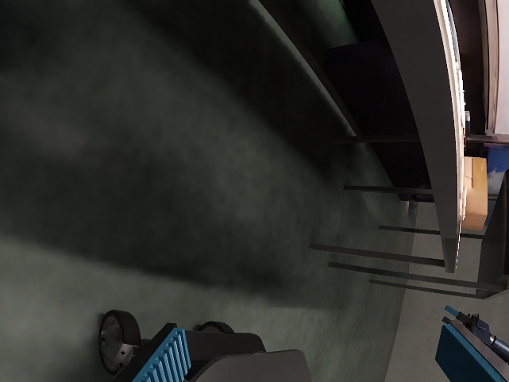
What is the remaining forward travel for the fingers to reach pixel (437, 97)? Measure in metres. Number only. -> 0.148
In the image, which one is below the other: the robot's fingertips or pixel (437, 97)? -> the robot's fingertips
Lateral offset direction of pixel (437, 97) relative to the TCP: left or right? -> right
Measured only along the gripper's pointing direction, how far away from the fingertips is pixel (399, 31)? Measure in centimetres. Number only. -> 9.8
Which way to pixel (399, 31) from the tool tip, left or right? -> right
